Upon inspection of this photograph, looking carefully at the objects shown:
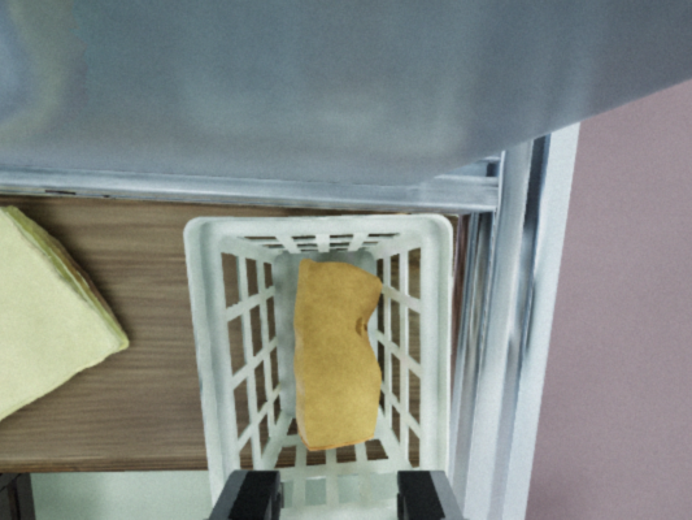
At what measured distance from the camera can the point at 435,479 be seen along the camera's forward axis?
0.085 m

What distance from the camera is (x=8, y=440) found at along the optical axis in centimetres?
17.3

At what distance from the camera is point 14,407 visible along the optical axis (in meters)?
0.159

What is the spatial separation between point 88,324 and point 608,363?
515mm

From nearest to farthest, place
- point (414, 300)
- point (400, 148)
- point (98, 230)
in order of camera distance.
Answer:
1. point (400, 148)
2. point (414, 300)
3. point (98, 230)

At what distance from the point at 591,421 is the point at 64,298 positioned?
0.544 m

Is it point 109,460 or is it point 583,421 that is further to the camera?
point 583,421

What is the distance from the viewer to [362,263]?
0.567 feet

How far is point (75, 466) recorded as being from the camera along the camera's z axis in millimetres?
179

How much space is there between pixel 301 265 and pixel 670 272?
455 mm

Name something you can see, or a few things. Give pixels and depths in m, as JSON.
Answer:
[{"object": "white plastic basket", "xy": [435, 293], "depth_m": 0.122}, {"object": "orange cloth", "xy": [323, 412], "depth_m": 0.139}]

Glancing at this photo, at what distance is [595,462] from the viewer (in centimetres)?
36.8

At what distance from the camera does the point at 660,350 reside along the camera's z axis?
0.351 meters

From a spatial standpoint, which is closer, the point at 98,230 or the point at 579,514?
the point at 98,230

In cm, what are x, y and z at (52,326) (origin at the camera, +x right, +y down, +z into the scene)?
(-16.5, 3.8, 16.0)

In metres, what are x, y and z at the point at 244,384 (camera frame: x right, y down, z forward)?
(-0.065, 0.079, 0.180)

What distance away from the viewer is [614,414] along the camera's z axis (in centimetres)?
36.0

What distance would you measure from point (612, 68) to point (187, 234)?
0.374 feet
